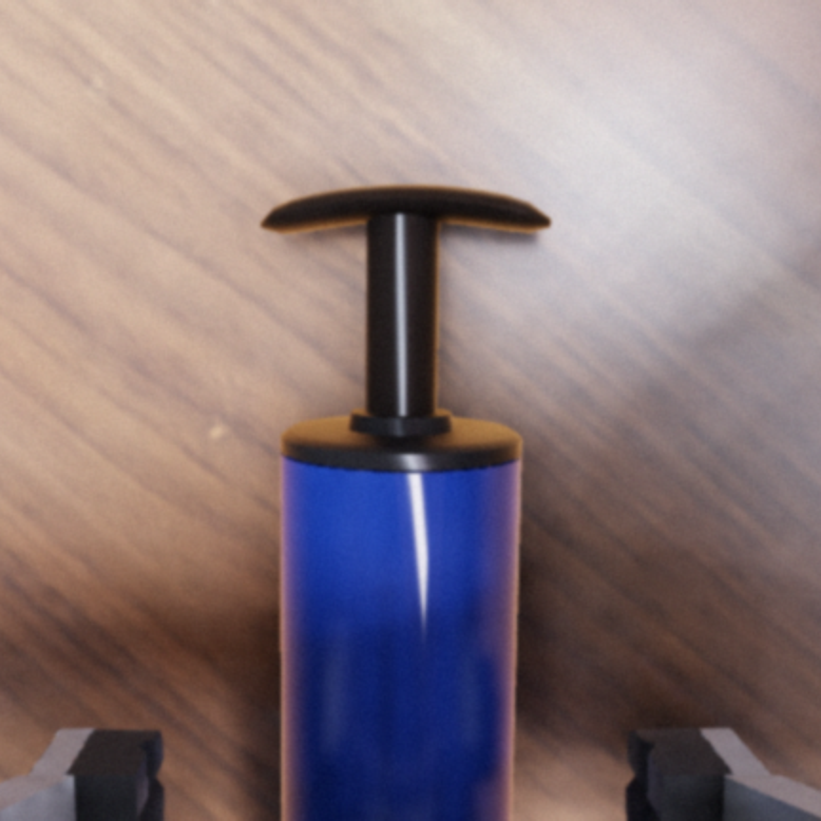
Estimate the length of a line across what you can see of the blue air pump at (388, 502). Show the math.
Physical size ≈ 3.4 cm
Edge pixels: (281, 502), (520, 502)
Apparent size = 520 - 281 = 239 px
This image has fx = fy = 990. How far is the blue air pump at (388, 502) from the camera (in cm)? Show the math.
Distance from the camera = focal length · physical size / apparent size = 990 · 3.4 / 239 = 14.1 cm
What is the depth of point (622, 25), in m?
0.152
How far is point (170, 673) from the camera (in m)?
0.181
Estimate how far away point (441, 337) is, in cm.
16.3
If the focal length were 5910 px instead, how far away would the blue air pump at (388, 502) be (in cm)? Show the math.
Distance from the camera = focal length · physical size / apparent size = 5910 · 3.4 / 239 = 84.1 cm
